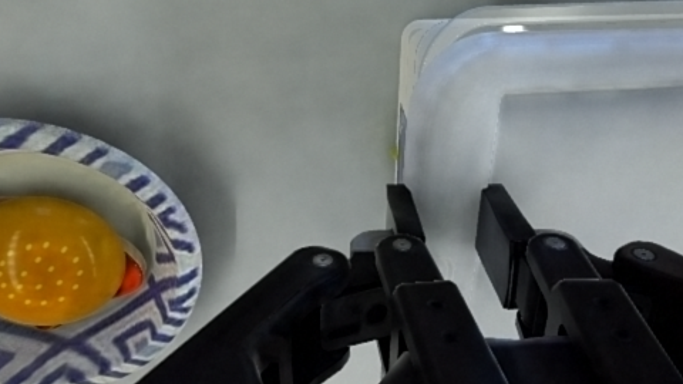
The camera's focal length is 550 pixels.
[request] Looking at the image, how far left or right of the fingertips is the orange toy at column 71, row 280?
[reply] 16.0 centimeters to the left
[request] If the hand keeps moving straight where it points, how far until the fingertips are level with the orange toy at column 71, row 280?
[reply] 7.6 centimeters
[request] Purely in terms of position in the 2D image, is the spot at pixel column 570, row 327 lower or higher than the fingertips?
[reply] lower
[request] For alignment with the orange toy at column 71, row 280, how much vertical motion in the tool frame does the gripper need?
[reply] 6.9 centimeters down
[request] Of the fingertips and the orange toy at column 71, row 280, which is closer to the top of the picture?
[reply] the fingertips
